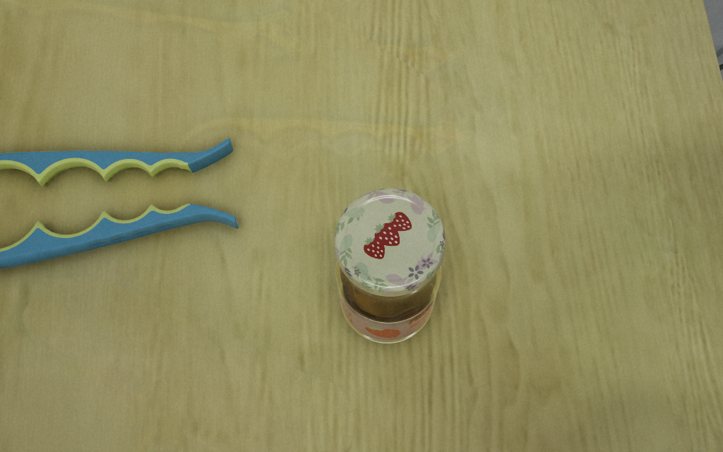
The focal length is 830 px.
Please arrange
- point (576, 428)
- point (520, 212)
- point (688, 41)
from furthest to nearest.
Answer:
point (688, 41)
point (520, 212)
point (576, 428)

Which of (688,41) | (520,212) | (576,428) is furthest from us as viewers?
(688,41)

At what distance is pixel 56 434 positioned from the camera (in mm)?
529

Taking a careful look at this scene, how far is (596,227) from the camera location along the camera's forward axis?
1.876ft

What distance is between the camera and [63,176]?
0.592 meters

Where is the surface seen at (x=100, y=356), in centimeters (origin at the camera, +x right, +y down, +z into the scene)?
(-17.2, 8.6, 54.6)

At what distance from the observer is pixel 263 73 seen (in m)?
0.619

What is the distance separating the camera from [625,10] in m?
0.633

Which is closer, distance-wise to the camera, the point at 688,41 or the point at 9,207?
the point at 9,207

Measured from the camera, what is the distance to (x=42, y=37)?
63.3 centimetres

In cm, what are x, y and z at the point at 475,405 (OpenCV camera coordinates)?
(7.3, 11.5, 53.1)

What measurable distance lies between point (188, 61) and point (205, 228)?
0.136 m

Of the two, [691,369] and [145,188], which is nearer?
[691,369]

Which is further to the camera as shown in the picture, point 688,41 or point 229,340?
point 688,41

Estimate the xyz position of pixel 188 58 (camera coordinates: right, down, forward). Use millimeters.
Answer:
(-131, -127, 625)

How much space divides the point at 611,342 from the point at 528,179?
0.413 ft

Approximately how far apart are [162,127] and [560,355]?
1.063 feet

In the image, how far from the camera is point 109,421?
53.1cm

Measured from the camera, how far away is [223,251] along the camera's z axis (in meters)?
0.570

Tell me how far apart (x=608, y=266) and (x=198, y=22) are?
0.354 metres

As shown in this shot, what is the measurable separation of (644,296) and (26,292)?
0.417 m

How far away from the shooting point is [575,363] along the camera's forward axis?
539mm

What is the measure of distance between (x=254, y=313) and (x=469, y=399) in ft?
0.500
